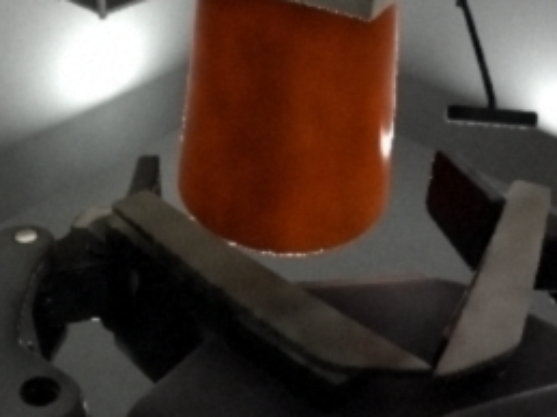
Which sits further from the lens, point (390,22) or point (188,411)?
point (390,22)

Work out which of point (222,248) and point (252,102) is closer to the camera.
point (222,248)

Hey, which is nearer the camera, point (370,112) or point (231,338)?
point (231,338)

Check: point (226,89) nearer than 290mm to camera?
yes

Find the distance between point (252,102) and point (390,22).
44mm

